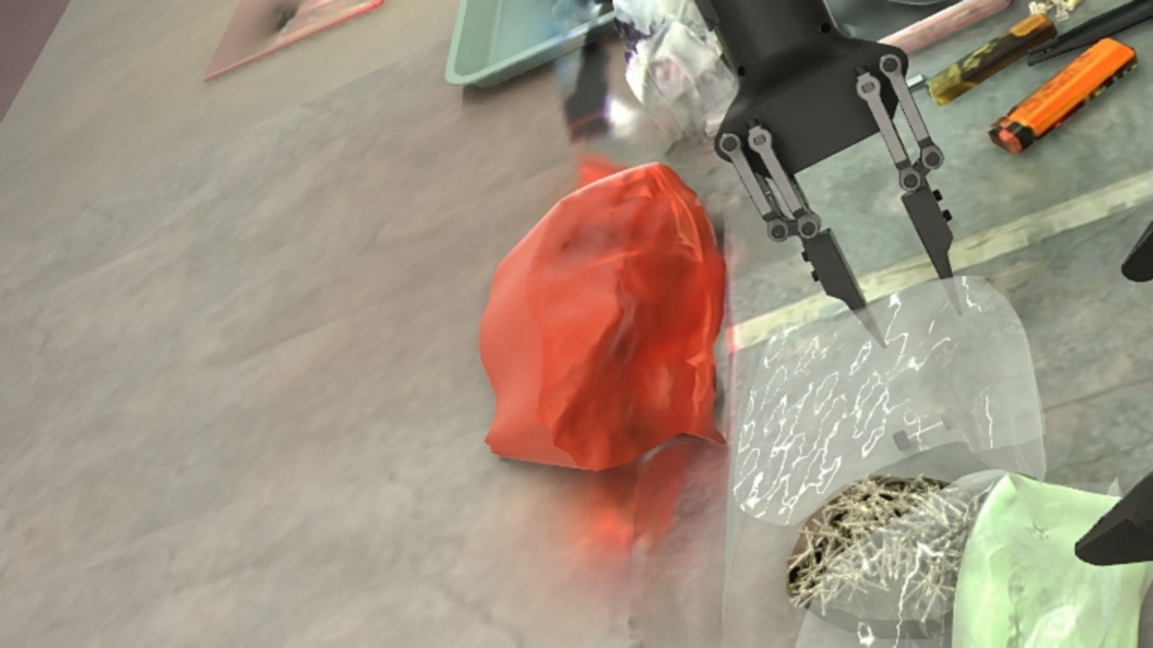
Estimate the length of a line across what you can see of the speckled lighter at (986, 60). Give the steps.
True size ~ 7.6 cm
Endpoints: (929, 97), (1050, 21)
Size in pixels = sqrt((1050 - 929)**2 + (97 - 21)**2) = 143 px
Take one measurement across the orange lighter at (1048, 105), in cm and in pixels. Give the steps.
True size ~ 8.3 cm
Endpoints: (997, 145), (1127, 46)
Size in pixels = sqrt((1127 - 997)**2 + (145 - 46)**2) = 163 px
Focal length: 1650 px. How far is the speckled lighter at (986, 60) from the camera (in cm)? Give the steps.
Depth = focal length * true size / size in pixels = 1650 * 7.6 / 143 = 87.7 cm
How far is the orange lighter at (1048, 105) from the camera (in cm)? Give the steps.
Depth = focal length * true size / size in pixels = 1650 * 8.3 / 163 = 84.0 cm
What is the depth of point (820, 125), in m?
0.729
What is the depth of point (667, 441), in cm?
83.2
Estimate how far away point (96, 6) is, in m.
1.827
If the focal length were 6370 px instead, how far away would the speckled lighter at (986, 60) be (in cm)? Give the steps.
Depth = focal length * true size / size in pixels = 6370 * 7.6 / 143 = 338.5 cm
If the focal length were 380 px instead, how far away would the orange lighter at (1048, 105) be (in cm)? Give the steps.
Depth = focal length * true size / size in pixels = 380 * 8.3 / 163 = 19.3 cm
